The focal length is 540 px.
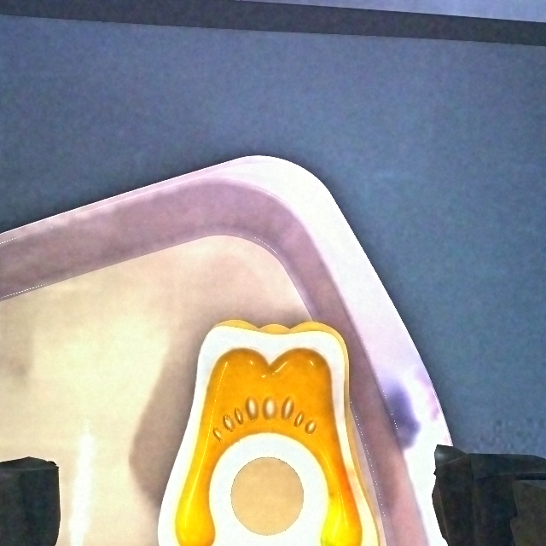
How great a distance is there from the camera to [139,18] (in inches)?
6.34

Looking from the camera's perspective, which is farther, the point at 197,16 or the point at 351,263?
the point at 197,16

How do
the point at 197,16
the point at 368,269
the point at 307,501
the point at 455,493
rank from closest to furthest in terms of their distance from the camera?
1. the point at 455,493
2. the point at 307,501
3. the point at 368,269
4. the point at 197,16

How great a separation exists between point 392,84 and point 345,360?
8.3cm

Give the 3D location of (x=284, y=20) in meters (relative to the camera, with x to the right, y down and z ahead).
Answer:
(0.003, -0.075, 0.161)

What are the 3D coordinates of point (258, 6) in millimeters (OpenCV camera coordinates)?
(-4, -80, 161)

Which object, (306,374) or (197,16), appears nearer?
(306,374)

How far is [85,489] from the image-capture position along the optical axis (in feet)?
0.470

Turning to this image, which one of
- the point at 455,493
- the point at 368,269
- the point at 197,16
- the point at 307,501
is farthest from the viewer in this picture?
the point at 197,16

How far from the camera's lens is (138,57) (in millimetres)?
159

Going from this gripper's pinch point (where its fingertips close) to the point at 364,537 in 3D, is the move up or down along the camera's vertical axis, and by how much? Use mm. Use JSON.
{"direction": "down", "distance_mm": 20}

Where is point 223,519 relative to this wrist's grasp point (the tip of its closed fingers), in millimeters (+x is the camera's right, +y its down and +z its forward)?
(-6, 18, 20)

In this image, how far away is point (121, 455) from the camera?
144 mm

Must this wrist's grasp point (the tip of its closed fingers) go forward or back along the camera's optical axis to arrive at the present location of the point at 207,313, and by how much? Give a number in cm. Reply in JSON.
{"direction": "forward", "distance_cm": 5.0}

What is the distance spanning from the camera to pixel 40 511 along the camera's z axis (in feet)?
0.283

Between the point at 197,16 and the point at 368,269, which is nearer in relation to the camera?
the point at 368,269

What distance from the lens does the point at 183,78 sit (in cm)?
15.8

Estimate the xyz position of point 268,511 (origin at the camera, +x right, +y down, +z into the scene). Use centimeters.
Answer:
(-0.1, 5.2, 11.8)

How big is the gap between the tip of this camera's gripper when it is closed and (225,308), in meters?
0.057

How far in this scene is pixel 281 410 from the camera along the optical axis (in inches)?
4.95

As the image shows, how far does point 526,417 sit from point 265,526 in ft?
0.255

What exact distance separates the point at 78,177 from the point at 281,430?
0.091 metres

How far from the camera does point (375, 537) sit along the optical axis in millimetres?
116

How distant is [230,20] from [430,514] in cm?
14.6

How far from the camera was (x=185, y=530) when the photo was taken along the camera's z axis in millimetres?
120

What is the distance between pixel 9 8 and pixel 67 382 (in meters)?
0.112

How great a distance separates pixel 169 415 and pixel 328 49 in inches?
4.46
